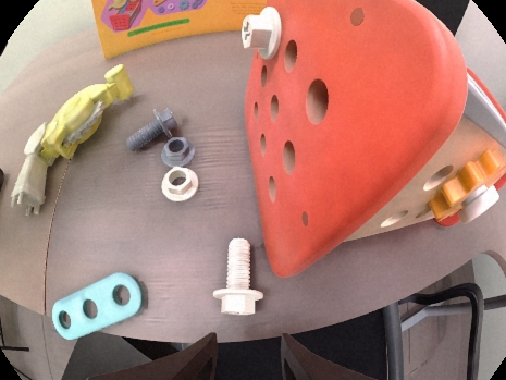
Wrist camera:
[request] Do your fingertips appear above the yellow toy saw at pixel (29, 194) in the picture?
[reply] No.
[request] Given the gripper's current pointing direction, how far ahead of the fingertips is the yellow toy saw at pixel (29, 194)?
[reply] Approx. 18 mm.
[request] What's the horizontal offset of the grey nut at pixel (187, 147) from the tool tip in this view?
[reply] Estimate: 56 mm left.
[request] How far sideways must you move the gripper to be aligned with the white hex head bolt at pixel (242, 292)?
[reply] Close to 4 mm left.
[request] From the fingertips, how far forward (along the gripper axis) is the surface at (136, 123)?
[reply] About 99 mm along the axis.
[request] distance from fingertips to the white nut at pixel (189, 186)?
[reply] I'd put it at 123 mm.
